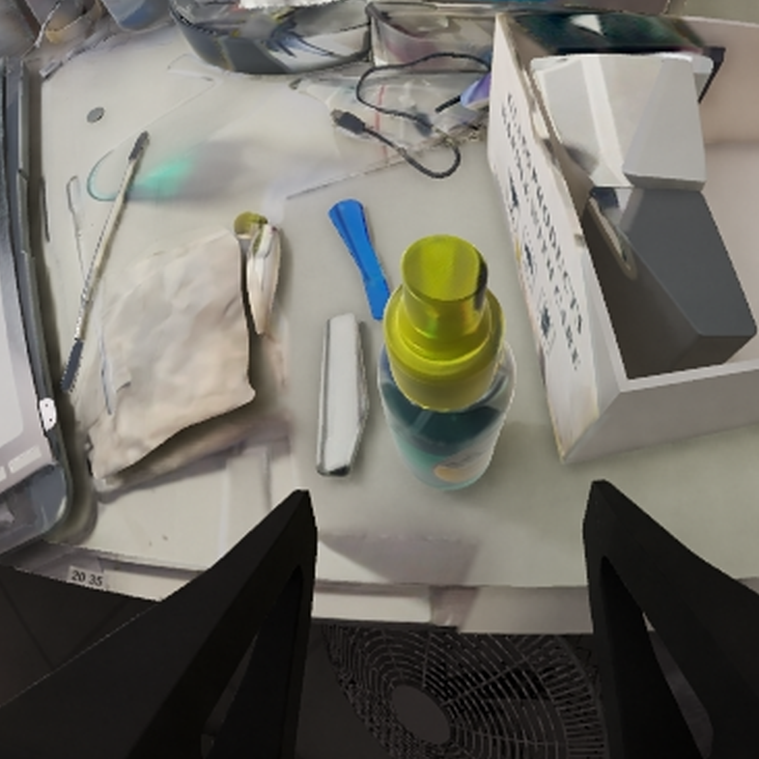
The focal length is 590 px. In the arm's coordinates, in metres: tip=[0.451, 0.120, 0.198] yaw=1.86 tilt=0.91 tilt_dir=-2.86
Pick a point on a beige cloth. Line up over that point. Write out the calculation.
Beige cloth: pixel (187, 314)
Going straight down, the gripper lands at: (445, 548)
Error right in the image ≈ -0.124 m
Error up in the image ≈ 0.106 m
Image right, in the arm's axes = (cos(yaw), sin(yaw)) = (cos(1.86), sin(1.86)) = (-0.285, 0.958)
Image up, in the arm's axes = (-sin(yaw), cos(yaw)) = (-0.958, -0.285)
Move = error right × image right + error up × image up = -0.124 × (-0.285, 0.958) + 0.106 × (-0.958, -0.285) = (-0.066, -0.149) m
New position = tip + move = (0.451, 0.120) + (-0.066, -0.149) = (0.385, -0.029) m
Distance to move = √((-0.066)² + (-0.149)²) = 0.163 m
Lined up before the move (within 0.02 m)? 0.163 ≥ 0.02, so no
